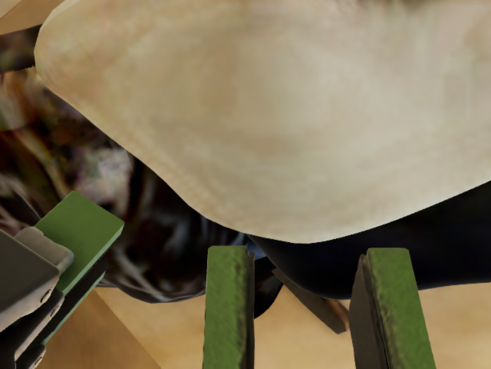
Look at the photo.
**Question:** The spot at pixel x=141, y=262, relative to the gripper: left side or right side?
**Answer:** left

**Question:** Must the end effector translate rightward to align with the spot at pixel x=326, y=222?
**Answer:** yes

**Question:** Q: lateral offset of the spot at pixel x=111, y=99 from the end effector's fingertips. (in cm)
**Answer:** left: 7.4

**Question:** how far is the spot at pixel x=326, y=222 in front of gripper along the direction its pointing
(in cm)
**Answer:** 12.0

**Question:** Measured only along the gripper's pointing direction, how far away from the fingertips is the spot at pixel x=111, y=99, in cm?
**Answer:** 14.9

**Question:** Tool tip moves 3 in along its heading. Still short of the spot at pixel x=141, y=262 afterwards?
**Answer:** yes

